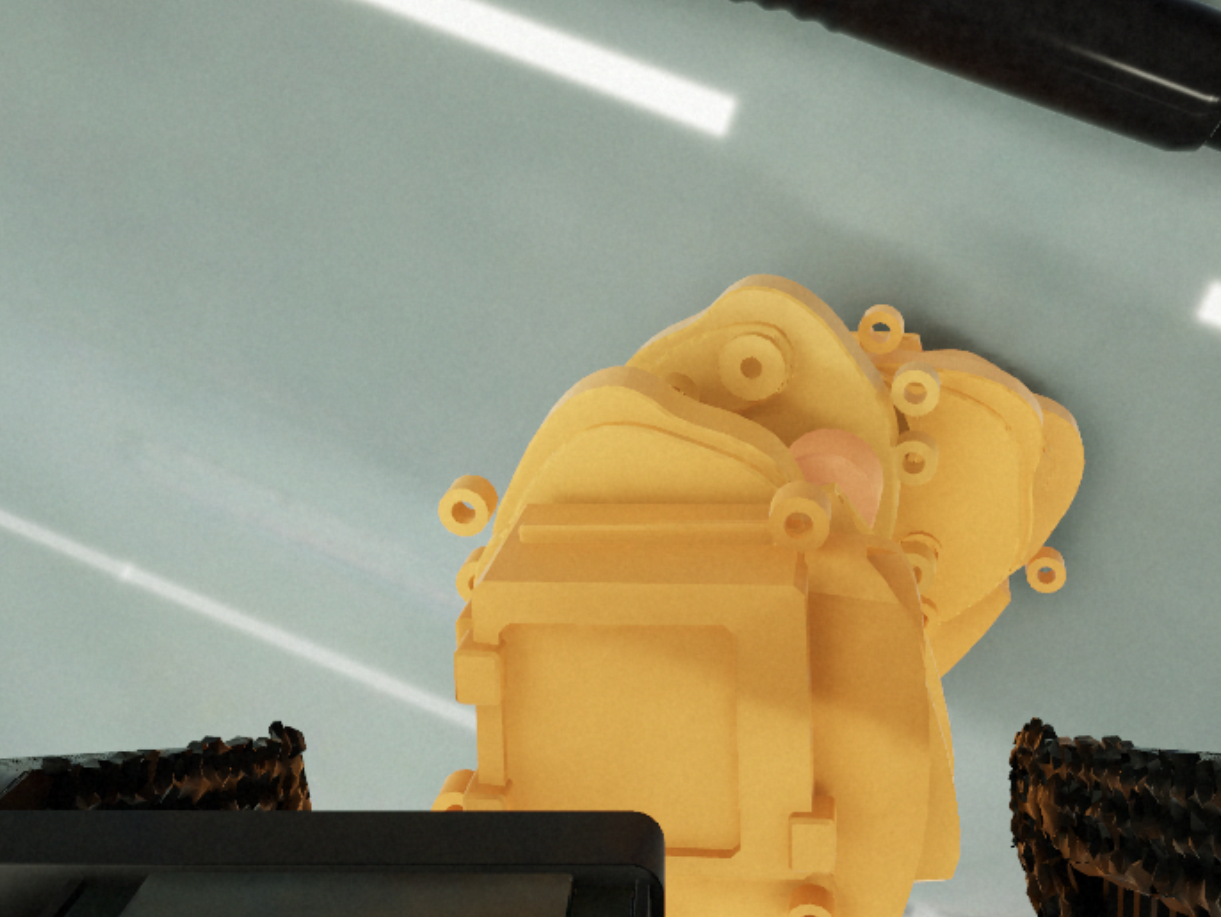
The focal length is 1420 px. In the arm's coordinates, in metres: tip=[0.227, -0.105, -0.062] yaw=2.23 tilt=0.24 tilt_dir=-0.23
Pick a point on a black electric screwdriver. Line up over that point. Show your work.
Black electric screwdriver: pixel (1056, 16)
Where the gripper would land: (685, 732)
Gap right in the picture ≈ 0.051 m
Gap up in the picture ≈ 0.093 m
Picture right, in the arm's axes = (cos(yaw), sin(yaw)) = (cos(2.23), sin(2.23)) = (-0.612, 0.790)
Picture up, in the arm's axes = (-sin(yaw), cos(yaw)) = (-0.790, -0.612)
Move = gap right × picture right + gap up × picture up = 0.051 × (-0.612, 0.790) + 0.093 × (-0.790, -0.612) = (-0.105, -0.017) m
New position = tip + move = (0.227, -0.105) + (-0.105, -0.017) = (0.122, -0.122) m
Distance to move = √((-0.105)² + (-0.017)²) = 0.106 m
Lined up to begin with (within 0.02 m)? 0.106 ≥ 0.02, so no
